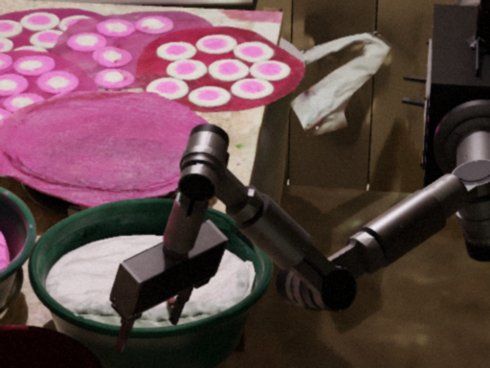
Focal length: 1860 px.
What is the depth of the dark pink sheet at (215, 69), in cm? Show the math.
Actual size ≈ 34.6 cm
Opposite edges: (135, 69), (305, 69)
Size in pixels = 305 − 135 = 170 px
Distance = focal length × actual size ÷ size in pixels = 1860 × 34.6 ÷ 170 = 378.6 cm
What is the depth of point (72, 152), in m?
3.362
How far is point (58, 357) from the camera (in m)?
2.867
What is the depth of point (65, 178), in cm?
328.4
